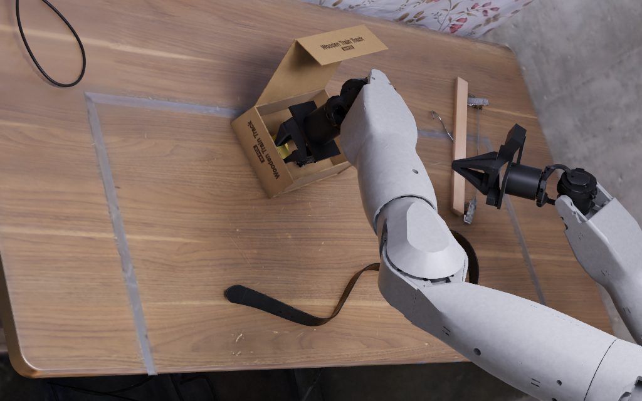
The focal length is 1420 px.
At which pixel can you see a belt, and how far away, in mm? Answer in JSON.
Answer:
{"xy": [237, 291], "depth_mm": 2238}

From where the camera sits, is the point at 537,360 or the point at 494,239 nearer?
the point at 537,360

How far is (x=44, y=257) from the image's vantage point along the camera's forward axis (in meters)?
2.018

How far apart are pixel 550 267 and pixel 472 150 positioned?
0.291 m

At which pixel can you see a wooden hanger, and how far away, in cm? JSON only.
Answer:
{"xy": [461, 131], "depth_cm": 288.6}

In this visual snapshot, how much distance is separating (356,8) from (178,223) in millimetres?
802

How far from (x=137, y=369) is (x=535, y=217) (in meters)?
1.176

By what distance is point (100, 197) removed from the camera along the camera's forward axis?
2142 mm

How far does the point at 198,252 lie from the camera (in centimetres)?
223.5

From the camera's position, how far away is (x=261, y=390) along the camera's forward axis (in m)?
3.438

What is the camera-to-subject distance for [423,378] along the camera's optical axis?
332.2cm

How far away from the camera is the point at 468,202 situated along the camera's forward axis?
281.6cm

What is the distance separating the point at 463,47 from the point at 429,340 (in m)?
0.787

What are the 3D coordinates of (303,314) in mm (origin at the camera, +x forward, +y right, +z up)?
(2312, -28, -186)

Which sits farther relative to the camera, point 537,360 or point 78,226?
point 78,226

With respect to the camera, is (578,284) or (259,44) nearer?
(259,44)

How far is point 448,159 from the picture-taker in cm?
283.5

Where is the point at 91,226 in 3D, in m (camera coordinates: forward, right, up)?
(2.104, -0.342, -0.039)

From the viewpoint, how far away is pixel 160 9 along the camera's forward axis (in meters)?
2.425
